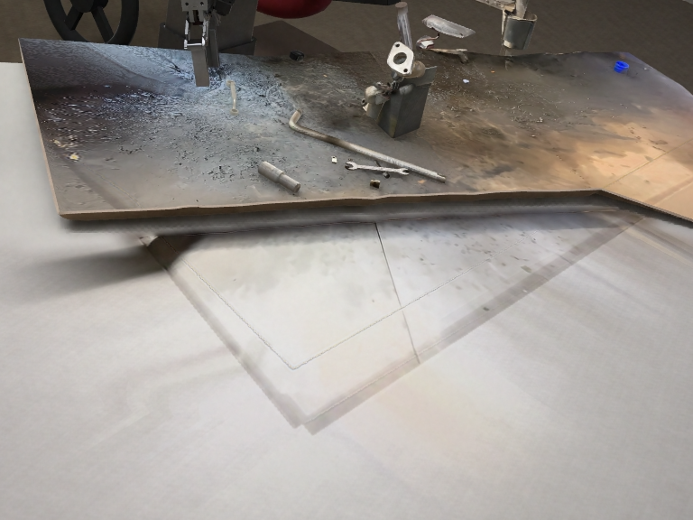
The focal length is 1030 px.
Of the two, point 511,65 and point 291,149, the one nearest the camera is point 291,149.
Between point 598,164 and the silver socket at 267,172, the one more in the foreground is the silver socket at 267,172.
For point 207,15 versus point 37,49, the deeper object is point 37,49.
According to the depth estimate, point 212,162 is 1.68 meters from the camera.
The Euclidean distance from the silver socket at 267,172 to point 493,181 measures 0.42 meters.
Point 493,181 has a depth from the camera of 1.83 meters.
